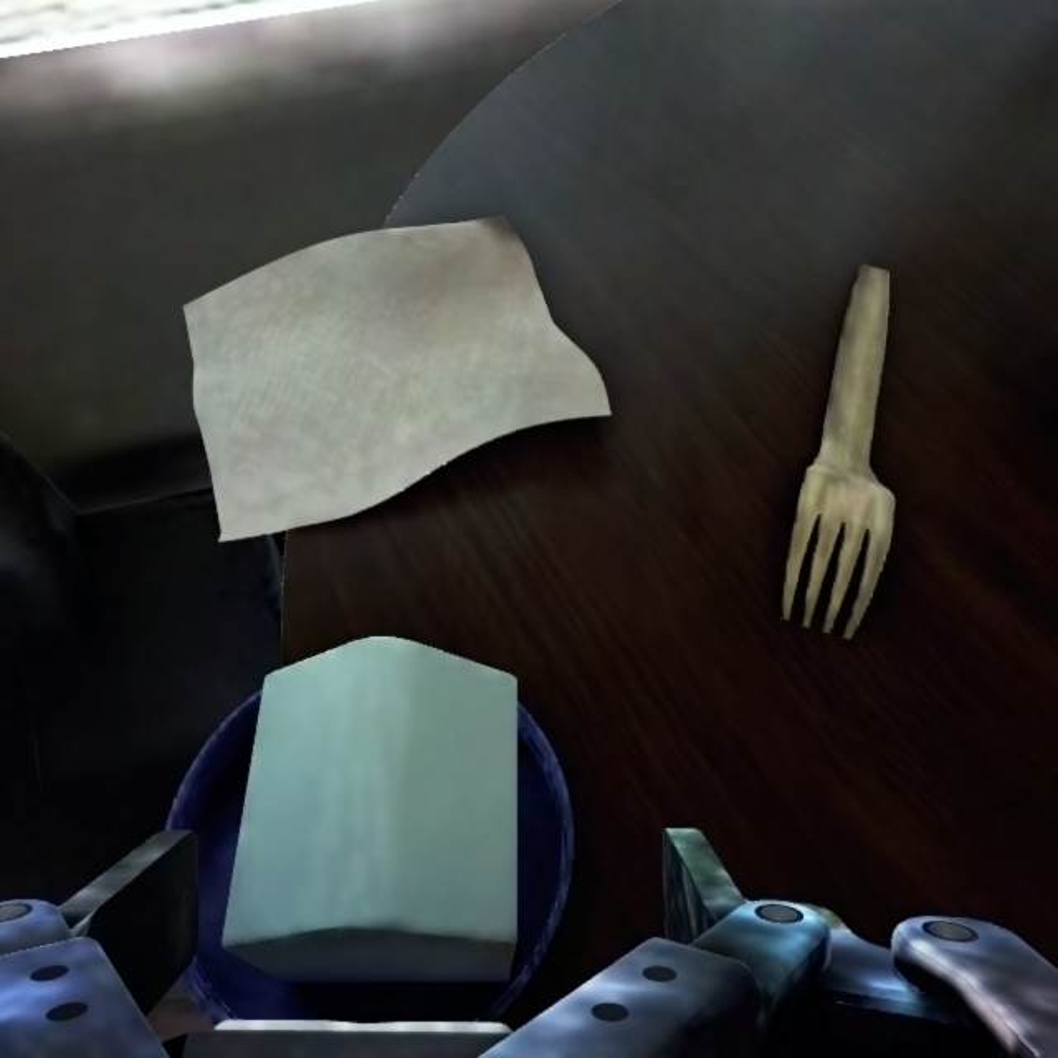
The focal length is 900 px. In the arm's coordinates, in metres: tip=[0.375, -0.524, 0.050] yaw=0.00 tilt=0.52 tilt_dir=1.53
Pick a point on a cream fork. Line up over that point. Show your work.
Cream fork: pixel (847, 493)
Going straight down, the gripper lands at: (451, 915)
Gap right in the picture ≈ 0.110 m
Gap up in the picture ≈ 0.113 m
Picture right, in the arm's axes = (cos(yaw), sin(yaw)) = (cos(0.00), sin(0.00)) = (1.000, 0.000)
Picture up, in the arm's axes = (-sin(yaw), cos(yaw)) = (0.000, 1.000)
Move = gap right × picture right + gap up × picture up = 0.110 × (1.000, 0.000) + 0.113 × (0.000, 1.000) = (0.110, 0.113) m
Goal = tip + move = (0.375, -0.524) + (0.110, 0.113) = (0.485, -0.411) m
Distance to move = √(0.110² + 0.113²) = 0.158 m
Already lined up (within 0.02 m)? 0.158 ≥ 0.02, so no
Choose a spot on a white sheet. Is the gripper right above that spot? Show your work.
White sheet: pixel (415, 364)
Going straight down, the gripper lands at: (451, 915)
Gap right in the picture ≈ -0.020 m
Gap up in the picture ≈ 0.168 m
Picture right, in the arm's axes = (cos(yaw), sin(yaw)) = (cos(0.00), sin(0.00)) = (1.000, 0.000)
Picture up, in the arm's axes = (-sin(yaw), cos(yaw)) = (0.000, 1.000)
Move = gap right × picture right + gap up × picture up = -0.020 × (1.000, 0.000) + 0.168 × (0.000, 1.000) = (-0.020, 0.168) m
Goal = tip + move = (0.375, -0.524) + (-0.020, 0.168) = (0.355, -0.356) m
Distance to move = √((-0.020)² + 0.168²) = 0.169 m
Lined up (within 0.02 m)? 0.169 ≥ 0.02, so no
